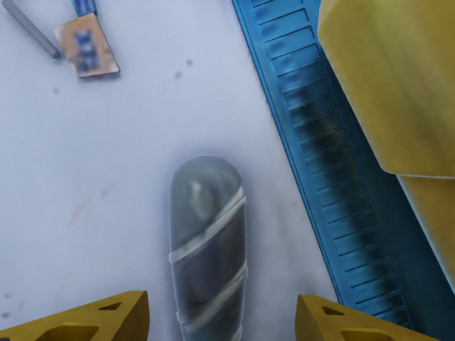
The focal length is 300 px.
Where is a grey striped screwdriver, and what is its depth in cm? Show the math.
Location: (203, 186)
Edge pixels: (170, 247), (246, 247)
Size in pixels = 246 − 170 = 76 px
Physical size ≈ 2.4 cm
Distance from the camera = focal length × physical size / size in pixels = 300 × 2.4 / 76 = 9.5 cm
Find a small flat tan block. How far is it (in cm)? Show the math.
Location: (96, 61)
Edge pixels: (61, 48), (103, 33)
Size in pixels = √((103 − 61)² + (48 − 33)²) = 45 px
Physical size ≈ 1.6 cm
Distance from the camera = focal length × physical size / size in pixels = 300 × 1.6 / 45 = 10.7 cm
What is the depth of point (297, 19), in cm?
10.6
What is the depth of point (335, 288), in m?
0.111
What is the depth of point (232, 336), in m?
0.095
